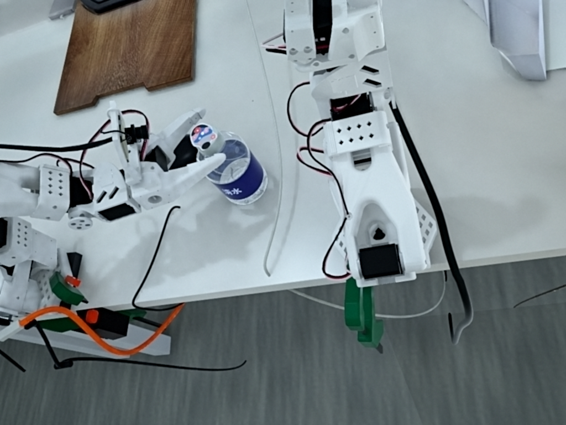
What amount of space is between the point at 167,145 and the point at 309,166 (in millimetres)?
178

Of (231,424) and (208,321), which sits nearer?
(231,424)

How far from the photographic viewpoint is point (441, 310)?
3.739 ft

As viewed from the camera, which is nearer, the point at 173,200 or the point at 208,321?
the point at 173,200

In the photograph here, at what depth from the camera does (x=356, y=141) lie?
370mm

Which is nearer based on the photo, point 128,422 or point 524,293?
point 524,293

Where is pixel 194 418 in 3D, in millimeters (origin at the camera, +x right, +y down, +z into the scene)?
(-236, 547, 1224)

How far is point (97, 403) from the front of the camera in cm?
132.8

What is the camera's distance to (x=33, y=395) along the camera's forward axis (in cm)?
140.5

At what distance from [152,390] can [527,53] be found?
121.7cm

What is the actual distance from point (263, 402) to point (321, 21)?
1076mm

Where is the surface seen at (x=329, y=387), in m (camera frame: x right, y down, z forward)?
(0.116, 0.437, 1.150)

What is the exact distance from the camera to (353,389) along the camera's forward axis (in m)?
1.13

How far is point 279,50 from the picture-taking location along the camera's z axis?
0.32m

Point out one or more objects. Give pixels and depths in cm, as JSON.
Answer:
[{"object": "wooden board", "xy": [155, 45], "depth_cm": 74.3}, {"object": "water bottle", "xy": [243, 167], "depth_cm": 51.3}, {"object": "white robot arm component", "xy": [303, 11], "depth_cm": 29.8}]

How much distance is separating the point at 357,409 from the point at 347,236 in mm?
875

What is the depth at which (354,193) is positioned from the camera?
0.38 meters

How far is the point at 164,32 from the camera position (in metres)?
0.75
